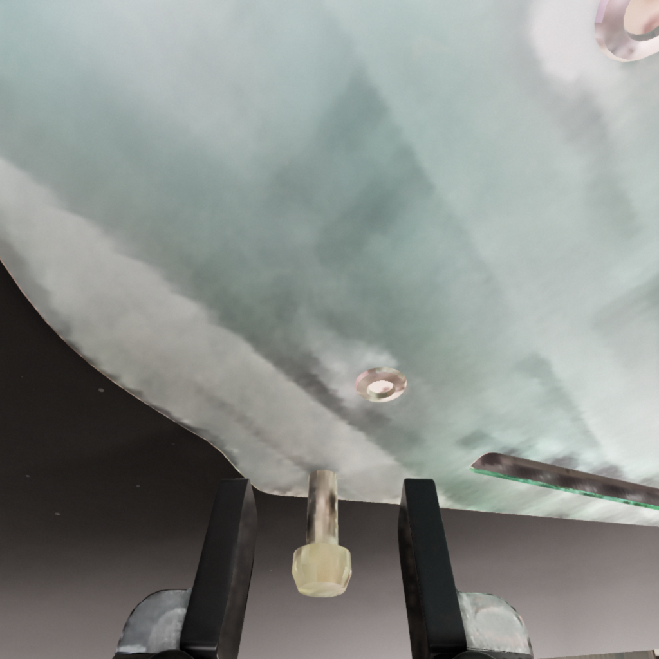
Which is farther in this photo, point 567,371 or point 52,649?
point 52,649

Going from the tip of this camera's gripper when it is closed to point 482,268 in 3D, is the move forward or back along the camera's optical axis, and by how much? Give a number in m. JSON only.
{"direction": "back", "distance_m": 0.043}

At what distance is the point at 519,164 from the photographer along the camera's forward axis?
64 millimetres

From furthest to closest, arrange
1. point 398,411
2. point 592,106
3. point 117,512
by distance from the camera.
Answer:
point 117,512
point 398,411
point 592,106

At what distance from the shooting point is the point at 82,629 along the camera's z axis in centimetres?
30.5

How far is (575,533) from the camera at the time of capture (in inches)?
7.95

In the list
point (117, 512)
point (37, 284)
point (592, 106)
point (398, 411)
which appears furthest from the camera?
point (117, 512)

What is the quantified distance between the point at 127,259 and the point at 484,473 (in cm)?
10.1

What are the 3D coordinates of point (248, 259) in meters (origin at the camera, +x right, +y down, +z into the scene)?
(-0.013, -0.011, 0.075)

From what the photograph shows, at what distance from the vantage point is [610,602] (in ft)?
0.88

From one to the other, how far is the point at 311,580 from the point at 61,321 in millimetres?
74

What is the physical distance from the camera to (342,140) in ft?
0.20

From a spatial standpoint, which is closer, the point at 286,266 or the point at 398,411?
the point at 286,266

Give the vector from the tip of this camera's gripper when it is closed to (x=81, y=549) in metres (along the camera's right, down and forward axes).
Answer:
(-0.113, 0.058, 0.094)

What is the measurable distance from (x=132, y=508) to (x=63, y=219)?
0.15 metres

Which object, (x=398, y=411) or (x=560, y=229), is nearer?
(x=560, y=229)

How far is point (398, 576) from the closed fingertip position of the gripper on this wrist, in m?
0.15

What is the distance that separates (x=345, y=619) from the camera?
0.952 feet

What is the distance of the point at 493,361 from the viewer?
3.62 inches

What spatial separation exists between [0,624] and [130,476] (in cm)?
23.3

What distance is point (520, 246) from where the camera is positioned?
0.07 metres

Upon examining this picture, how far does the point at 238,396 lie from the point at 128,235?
0.04 metres

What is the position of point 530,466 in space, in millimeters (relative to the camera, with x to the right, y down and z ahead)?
(57, 39, 131)

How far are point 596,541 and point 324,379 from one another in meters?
0.19

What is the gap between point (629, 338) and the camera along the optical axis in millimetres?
87

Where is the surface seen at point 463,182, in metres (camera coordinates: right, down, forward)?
(0.019, -0.021, 0.065)

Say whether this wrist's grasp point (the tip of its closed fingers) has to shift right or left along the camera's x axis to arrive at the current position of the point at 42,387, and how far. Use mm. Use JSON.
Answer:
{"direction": "left", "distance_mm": 81}
